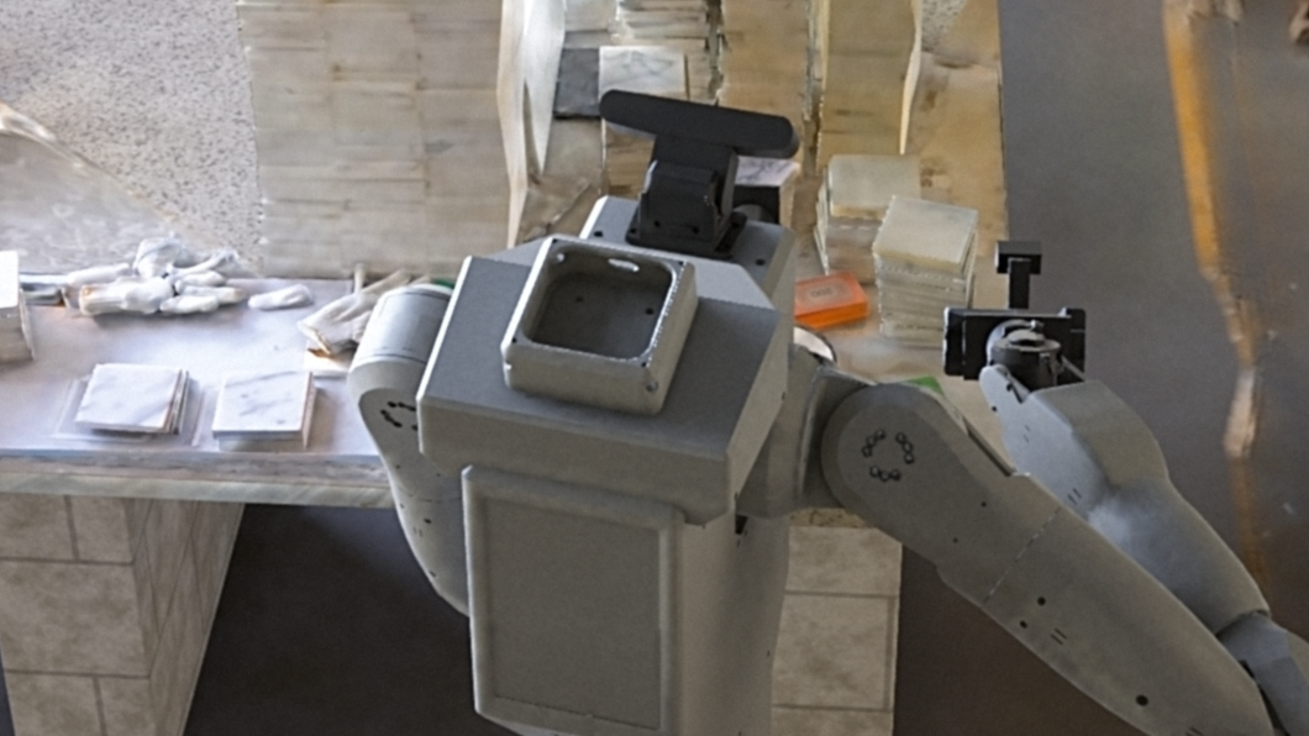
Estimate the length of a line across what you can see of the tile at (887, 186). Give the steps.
Physical size ≈ 10.8 cm
Endpoints: (830, 187), (921, 186)
Apparent size = √((921 - 830)² + (187 - 186)²) = 91 px
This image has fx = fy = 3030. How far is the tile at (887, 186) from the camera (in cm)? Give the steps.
Depth = focal length × physical size / apparent size = 3030 × 10.8 / 91 = 359.6 cm
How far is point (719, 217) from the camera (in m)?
2.65
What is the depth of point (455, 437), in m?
2.42
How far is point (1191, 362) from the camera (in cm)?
474.4
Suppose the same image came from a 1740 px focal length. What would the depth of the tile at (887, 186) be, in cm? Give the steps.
Depth = focal length × physical size / apparent size = 1740 × 10.8 / 91 = 206.5 cm
